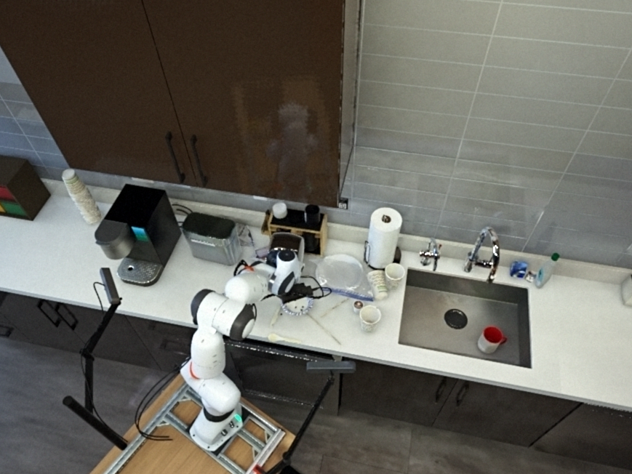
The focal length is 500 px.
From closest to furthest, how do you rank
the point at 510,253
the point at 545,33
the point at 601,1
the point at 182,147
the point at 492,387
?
1. the point at 601,1
2. the point at 545,33
3. the point at 182,147
4. the point at 492,387
5. the point at 510,253

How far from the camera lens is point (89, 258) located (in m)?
2.460

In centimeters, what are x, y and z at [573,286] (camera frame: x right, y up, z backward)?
(120.0, -22.9, -231.8)

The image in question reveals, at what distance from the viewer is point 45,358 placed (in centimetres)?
305.5

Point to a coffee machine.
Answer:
(136, 237)

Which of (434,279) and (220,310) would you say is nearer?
(220,310)

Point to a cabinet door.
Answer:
(518, 416)

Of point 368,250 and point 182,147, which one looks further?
point 368,250

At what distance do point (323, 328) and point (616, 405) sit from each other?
122.3 centimetres

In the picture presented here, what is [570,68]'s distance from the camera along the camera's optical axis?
5.188 feet

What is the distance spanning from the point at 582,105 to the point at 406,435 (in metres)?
1.917

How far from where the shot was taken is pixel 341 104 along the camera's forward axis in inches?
58.64

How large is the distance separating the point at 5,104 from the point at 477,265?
2293mm

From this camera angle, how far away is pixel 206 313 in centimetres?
156.3

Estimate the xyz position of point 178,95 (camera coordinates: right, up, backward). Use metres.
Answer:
(-0.434, 0.446, -1.570)

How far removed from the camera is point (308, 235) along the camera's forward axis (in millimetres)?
2345

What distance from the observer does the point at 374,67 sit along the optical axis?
172.3cm

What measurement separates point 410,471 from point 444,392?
0.655 metres

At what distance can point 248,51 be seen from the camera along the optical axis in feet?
4.563
